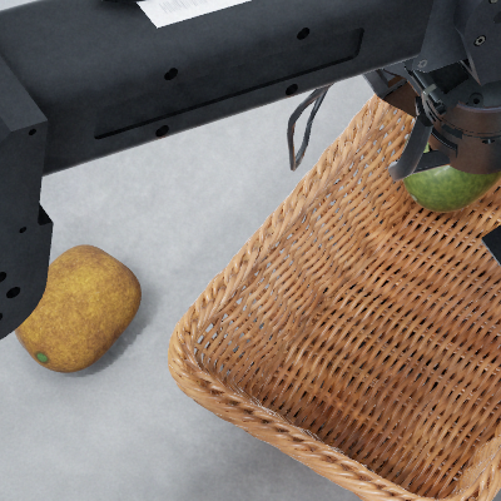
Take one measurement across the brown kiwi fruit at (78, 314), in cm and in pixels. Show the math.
True size: about 7.2 cm
Opposite edges: (50, 370), (110, 255)
Size in pixels = sqrt((110 - 50)^2 + (370 - 255)^2) = 130 px
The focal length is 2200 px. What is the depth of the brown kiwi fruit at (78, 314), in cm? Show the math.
Distance = focal length * true size / size in pixels = 2200 * 7.2 / 130 = 121.8 cm
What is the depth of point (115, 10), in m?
0.835
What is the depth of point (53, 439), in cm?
121.6
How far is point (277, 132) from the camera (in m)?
1.336
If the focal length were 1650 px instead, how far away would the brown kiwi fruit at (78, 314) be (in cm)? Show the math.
Distance = focal length * true size / size in pixels = 1650 * 7.2 / 130 = 91.4 cm
